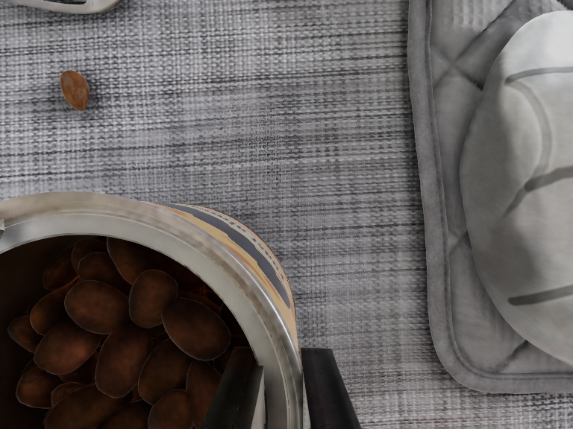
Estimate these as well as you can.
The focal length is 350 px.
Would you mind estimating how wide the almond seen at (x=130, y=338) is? I'd put it at 1.2 centimeters.
